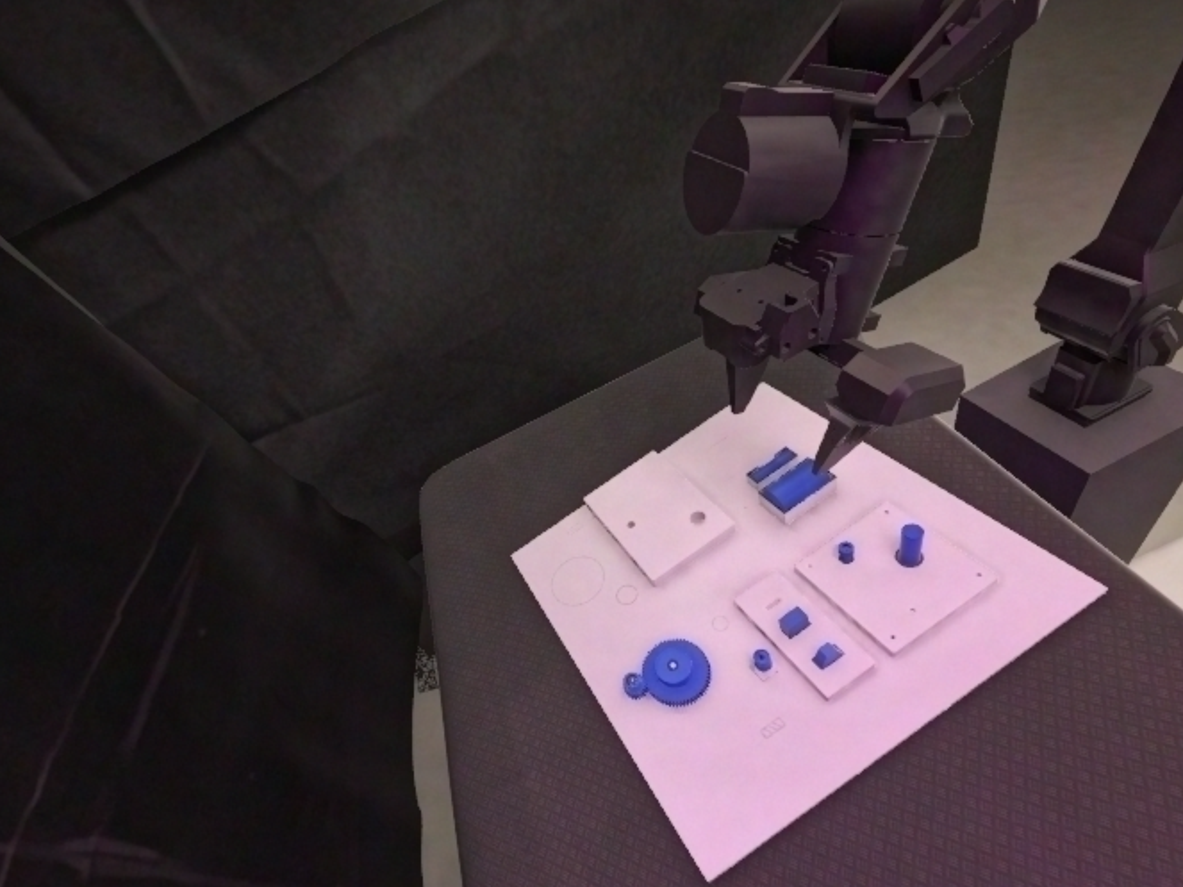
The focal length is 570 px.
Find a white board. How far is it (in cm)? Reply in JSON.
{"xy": [698, 502], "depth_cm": 62.4}
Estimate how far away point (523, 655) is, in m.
0.613
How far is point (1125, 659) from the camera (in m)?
0.418
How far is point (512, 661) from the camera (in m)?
0.614
